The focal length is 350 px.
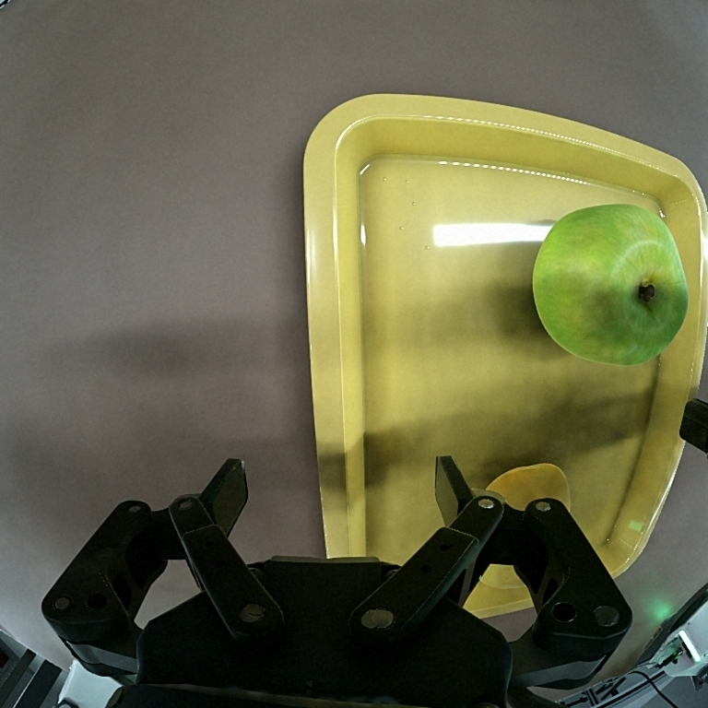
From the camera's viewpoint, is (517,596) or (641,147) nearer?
(641,147)

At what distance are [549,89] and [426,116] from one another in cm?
11.2

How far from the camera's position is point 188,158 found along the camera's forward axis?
162 millimetres

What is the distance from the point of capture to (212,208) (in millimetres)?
169

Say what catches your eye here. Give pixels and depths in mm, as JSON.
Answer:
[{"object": "green apple", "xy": [617, 289], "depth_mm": 109}]

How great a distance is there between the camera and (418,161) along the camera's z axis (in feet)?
0.526

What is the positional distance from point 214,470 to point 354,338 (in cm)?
12.8

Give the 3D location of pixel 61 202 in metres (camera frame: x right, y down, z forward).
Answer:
(-0.204, -0.106, 0.163)

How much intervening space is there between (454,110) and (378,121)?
37mm

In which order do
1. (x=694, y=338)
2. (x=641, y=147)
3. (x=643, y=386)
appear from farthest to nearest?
(x=643, y=386)
(x=694, y=338)
(x=641, y=147)

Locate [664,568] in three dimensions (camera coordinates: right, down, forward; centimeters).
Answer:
(39.0, 26.9, 24.6)

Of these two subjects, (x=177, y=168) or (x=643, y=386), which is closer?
(x=177, y=168)

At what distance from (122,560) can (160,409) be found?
0.135m

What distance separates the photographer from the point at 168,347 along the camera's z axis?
7.31 inches

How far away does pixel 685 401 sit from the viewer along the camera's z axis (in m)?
0.161

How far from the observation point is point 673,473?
173 millimetres

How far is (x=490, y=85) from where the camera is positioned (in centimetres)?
15.2

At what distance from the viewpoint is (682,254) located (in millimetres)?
153
